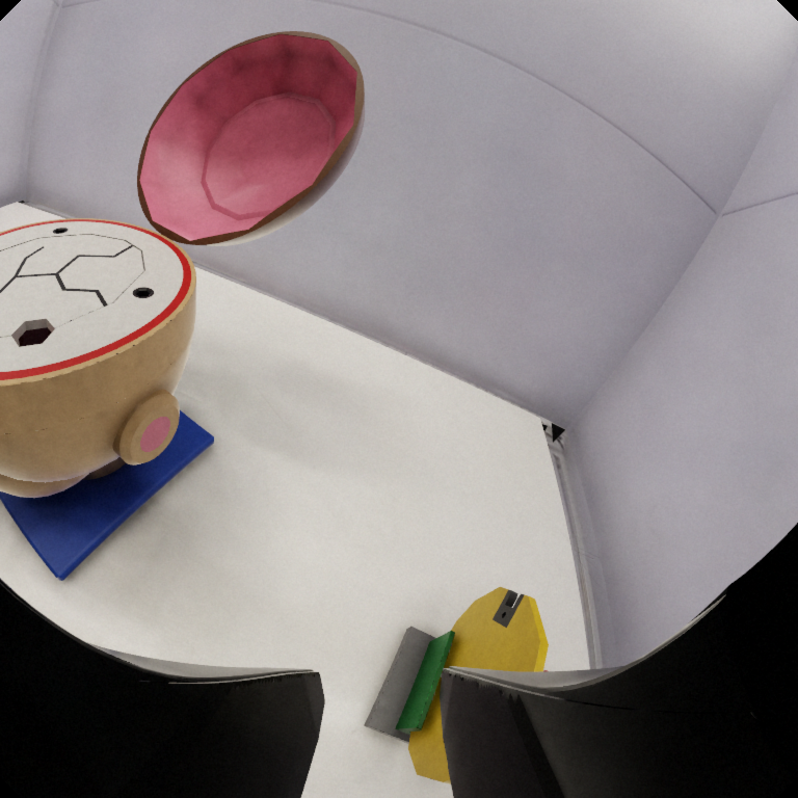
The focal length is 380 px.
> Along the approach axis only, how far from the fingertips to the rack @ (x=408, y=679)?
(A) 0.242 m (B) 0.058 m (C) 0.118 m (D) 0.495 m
C
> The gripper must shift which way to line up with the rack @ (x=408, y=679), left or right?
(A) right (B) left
A
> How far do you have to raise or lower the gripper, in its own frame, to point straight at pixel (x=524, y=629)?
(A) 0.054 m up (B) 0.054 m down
B
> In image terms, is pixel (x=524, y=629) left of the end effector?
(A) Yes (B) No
B
